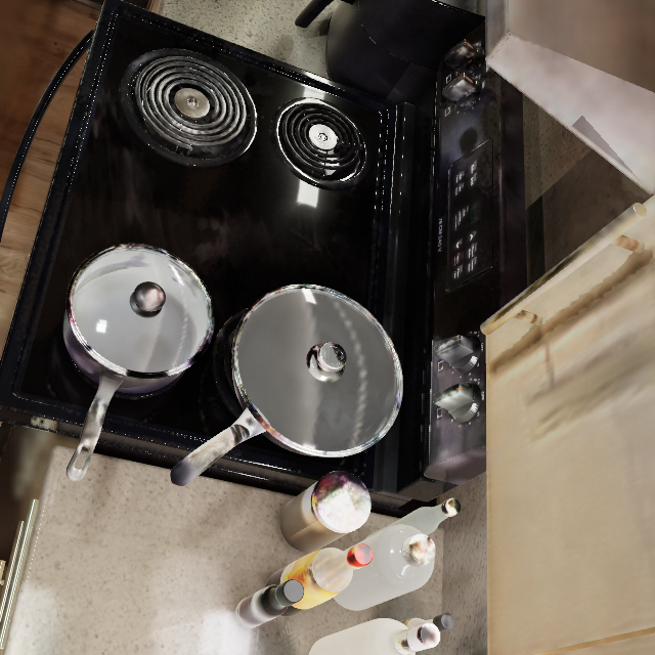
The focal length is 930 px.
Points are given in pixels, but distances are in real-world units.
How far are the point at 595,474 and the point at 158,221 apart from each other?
0.916m

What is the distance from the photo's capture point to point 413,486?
1.331 m

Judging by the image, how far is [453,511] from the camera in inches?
46.85

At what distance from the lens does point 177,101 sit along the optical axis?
1.516 m

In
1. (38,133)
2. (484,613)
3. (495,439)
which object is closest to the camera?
(495,439)

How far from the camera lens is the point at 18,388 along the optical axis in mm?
1224

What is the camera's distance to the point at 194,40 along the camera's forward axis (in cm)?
160.0

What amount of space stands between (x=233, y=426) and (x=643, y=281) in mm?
678

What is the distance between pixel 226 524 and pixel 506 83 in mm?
788

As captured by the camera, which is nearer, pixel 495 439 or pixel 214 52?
pixel 495 439

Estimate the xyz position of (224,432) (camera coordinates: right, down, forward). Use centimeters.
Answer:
(-13.4, 13.6, 120.5)

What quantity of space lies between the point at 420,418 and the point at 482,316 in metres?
0.188

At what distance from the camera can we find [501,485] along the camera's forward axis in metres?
0.781

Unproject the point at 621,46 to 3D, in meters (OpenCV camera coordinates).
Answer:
(0.208, -0.199, 0.655)

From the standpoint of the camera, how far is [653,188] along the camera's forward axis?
0.690m

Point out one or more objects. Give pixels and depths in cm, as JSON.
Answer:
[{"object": "pan", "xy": [232, 435], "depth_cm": 121.0}, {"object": "cookware", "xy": [132, 313], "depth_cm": 120.3}, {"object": "jar", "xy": [319, 519], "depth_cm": 123.2}]

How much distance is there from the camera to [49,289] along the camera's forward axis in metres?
1.301

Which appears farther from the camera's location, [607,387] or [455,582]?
[455,582]
